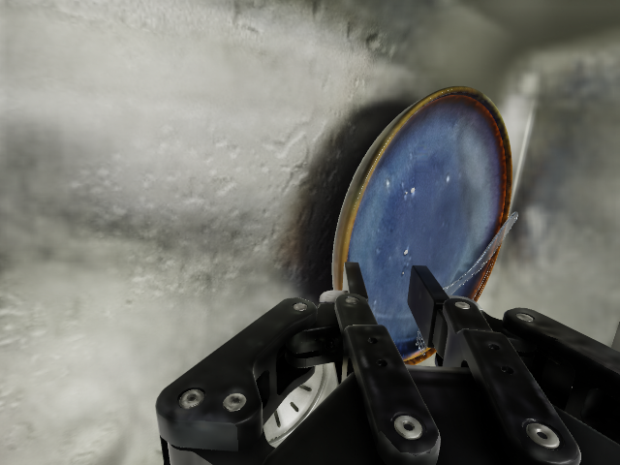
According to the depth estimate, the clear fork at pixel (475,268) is 310 mm from the camera.
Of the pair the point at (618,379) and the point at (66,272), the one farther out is the point at (66,272).
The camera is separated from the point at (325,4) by 169 mm.
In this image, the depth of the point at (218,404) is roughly 73 mm.
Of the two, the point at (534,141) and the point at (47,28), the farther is the point at (534,141).
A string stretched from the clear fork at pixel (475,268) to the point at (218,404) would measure 294 mm.
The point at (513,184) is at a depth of 342 mm.
